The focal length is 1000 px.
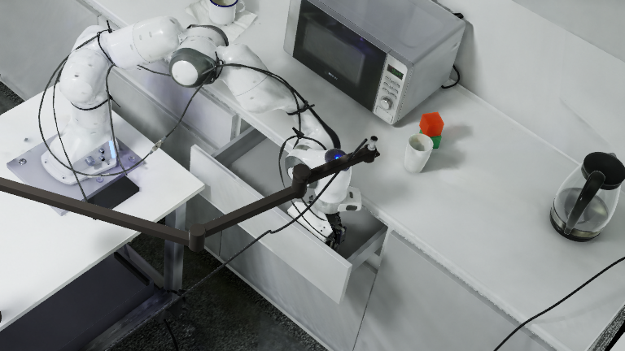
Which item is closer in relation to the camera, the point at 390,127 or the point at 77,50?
the point at 77,50

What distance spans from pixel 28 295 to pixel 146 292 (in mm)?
759

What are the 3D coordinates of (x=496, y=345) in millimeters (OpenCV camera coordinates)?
(501, 463, 2723)

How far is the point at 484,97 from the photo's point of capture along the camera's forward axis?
120.95 inches

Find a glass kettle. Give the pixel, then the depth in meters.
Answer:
[587,212], 2.662 meters

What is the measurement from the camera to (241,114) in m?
2.948

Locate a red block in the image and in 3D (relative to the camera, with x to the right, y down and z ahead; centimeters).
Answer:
[432,120], at (34.2, -15.6, 285.5)

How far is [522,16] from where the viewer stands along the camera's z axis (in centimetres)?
280.9

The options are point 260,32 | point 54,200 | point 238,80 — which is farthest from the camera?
point 260,32

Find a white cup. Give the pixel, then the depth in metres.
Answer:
[227,8], 3.104 metres

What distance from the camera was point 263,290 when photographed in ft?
11.288

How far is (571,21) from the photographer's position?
91.09 inches

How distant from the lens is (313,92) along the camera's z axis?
3.013 meters

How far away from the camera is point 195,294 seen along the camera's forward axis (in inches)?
139.84

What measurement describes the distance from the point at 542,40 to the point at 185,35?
100.2 cm

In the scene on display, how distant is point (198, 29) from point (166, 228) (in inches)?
27.70

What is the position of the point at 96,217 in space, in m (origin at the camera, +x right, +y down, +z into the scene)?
(-0.447, 0.087, 2.074)

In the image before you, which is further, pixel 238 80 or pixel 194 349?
pixel 194 349

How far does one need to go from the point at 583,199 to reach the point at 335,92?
83.3cm

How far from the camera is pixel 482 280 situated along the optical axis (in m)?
2.629
